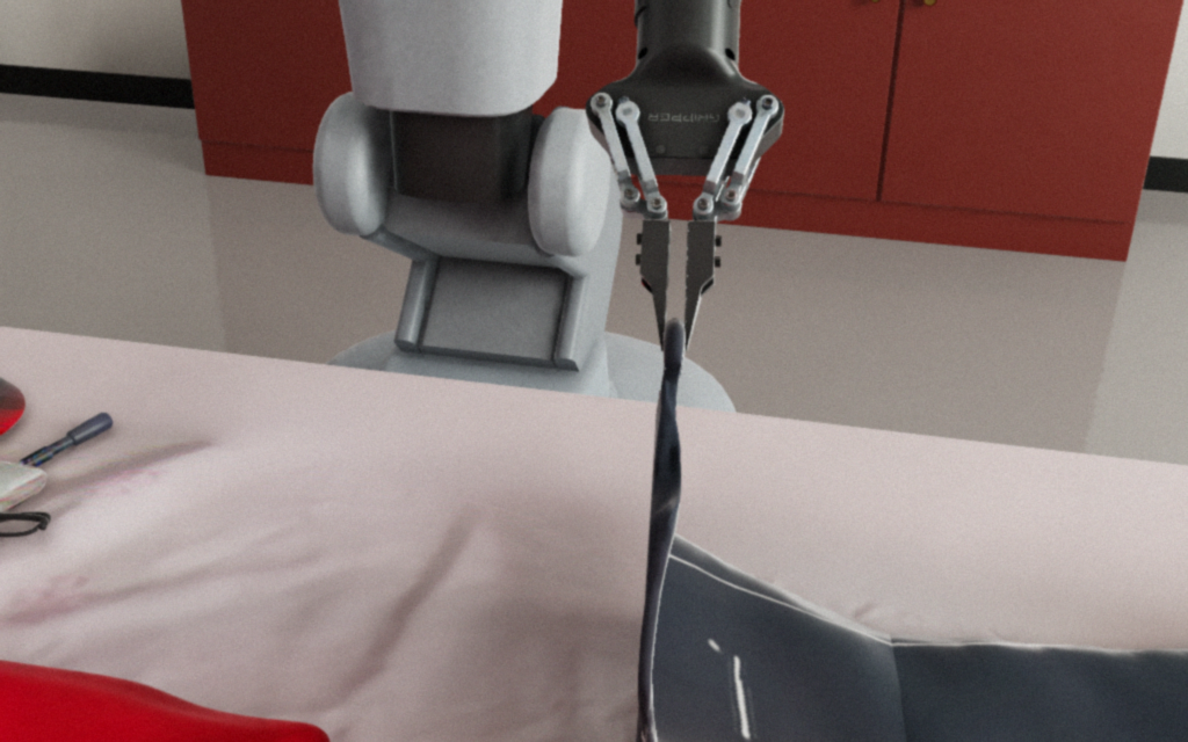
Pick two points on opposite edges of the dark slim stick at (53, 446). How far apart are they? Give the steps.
Physical size ≈ 7.7 cm
Edges: (19, 464), (111, 418)
Size in the image = √((111 - 19)² + (464 - 418)²) = 103 px
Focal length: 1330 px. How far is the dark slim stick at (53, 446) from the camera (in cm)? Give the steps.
Distance = focal length · physical size / size in the image = 1330 · 7.7 / 103 = 99.4 cm
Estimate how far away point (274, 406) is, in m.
1.058
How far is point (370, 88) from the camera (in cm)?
119.3
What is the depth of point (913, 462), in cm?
99.7
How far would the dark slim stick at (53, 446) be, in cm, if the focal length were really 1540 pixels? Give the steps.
Distance = focal length · physical size / size in the image = 1540 · 7.7 / 103 = 115.1 cm
